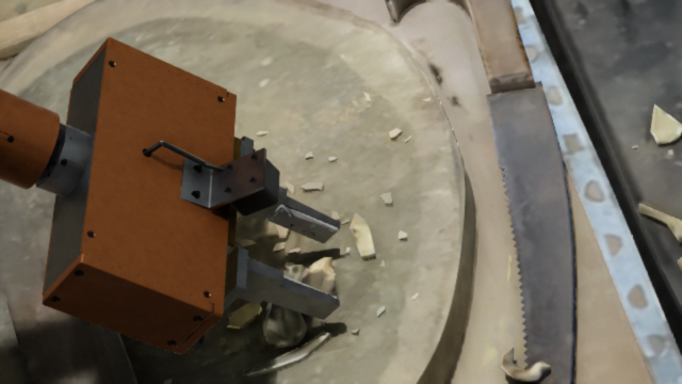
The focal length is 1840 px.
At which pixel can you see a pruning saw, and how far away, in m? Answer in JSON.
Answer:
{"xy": [532, 205], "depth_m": 1.082}

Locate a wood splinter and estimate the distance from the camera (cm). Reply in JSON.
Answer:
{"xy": [360, 238], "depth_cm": 106.4}

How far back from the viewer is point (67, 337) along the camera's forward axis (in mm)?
1070

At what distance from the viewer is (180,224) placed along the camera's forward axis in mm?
962

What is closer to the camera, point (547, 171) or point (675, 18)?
point (547, 171)

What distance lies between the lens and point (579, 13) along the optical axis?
119.9 cm

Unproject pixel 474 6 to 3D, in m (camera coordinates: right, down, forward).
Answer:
(0.086, -0.119, 1.181)

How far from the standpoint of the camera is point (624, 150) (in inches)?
43.87

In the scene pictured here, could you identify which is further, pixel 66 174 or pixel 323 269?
pixel 323 269

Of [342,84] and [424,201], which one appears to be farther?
[342,84]

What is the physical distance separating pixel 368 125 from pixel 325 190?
0.054 metres

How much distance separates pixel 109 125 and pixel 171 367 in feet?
0.517

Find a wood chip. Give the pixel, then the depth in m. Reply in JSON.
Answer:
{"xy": [670, 128], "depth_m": 1.110}

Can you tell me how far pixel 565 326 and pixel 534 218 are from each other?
8.0 cm

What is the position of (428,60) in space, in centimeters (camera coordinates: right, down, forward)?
(5.7, -8.5, 119.3)

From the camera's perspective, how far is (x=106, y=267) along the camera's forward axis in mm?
917

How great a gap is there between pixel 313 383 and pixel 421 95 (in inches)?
8.34

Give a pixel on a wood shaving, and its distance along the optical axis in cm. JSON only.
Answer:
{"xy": [512, 371], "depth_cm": 101.1}

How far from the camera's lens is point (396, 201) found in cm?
108.3

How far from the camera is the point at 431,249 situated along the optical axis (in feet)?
3.456

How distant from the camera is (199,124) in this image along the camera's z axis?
101.2 cm
